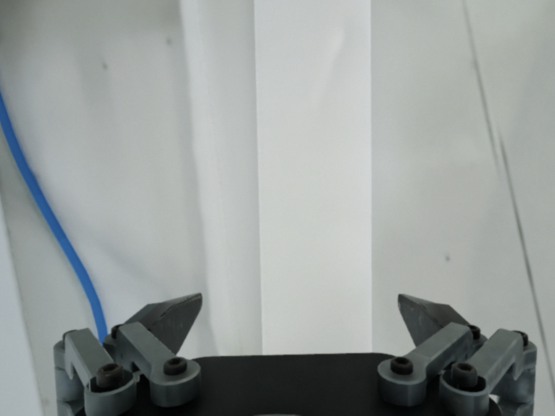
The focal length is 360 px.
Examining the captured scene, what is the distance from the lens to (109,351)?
117 millimetres

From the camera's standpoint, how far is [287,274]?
321 millimetres

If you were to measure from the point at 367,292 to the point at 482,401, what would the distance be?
243 mm

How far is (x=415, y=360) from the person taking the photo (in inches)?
3.34

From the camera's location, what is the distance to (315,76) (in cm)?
31.6

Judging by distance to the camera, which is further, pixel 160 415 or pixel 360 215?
pixel 360 215

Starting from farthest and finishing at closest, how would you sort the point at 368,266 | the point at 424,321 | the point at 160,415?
1. the point at 368,266
2. the point at 424,321
3. the point at 160,415

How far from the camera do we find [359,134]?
0.309 m

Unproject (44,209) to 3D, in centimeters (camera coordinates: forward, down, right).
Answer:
(39.1, 0.2, -23.6)

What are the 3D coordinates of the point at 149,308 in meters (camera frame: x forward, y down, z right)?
(0.149, 0.040, -0.051)

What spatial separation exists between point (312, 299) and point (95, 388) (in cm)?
24.7

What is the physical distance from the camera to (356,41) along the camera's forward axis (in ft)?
1.015

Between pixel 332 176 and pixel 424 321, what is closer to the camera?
pixel 424 321

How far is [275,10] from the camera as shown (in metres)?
0.321

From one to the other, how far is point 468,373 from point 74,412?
109mm

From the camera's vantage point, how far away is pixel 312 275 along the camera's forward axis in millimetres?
317
